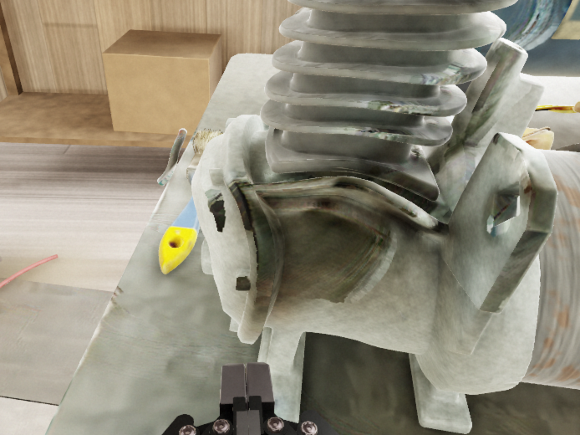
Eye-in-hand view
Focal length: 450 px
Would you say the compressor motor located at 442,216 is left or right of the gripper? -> Right
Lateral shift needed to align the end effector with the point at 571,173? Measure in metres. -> Right by 0.153 m
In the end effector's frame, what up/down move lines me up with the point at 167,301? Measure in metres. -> Down by 0.054 m
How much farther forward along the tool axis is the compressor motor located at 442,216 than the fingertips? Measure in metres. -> 0.035 m
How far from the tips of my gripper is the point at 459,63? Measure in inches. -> 5.6 in
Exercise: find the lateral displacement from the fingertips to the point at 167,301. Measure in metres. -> Left by 0.048 m
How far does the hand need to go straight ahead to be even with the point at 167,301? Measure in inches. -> 4.9 in
